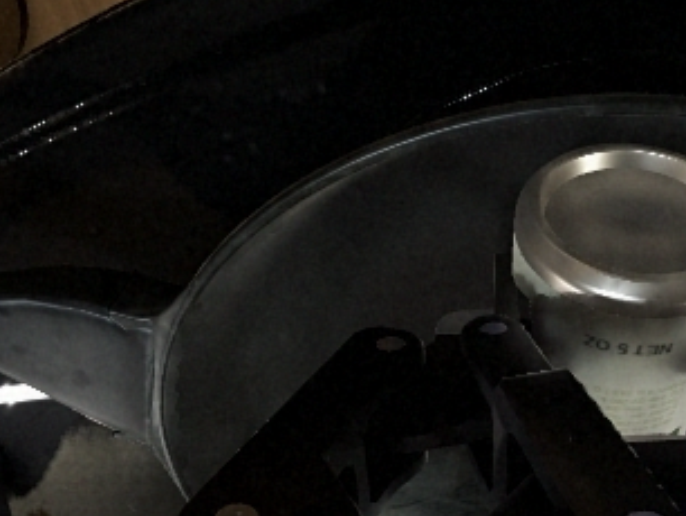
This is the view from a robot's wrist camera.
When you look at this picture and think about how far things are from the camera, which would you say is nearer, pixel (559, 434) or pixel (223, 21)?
pixel (559, 434)

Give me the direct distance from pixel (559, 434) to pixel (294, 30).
6 inches

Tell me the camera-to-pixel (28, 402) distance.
13 inches

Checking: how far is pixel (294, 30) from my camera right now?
7 inches

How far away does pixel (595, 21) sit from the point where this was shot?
7 inches

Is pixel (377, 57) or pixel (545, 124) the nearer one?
pixel (545, 124)

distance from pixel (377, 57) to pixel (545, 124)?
2 inches

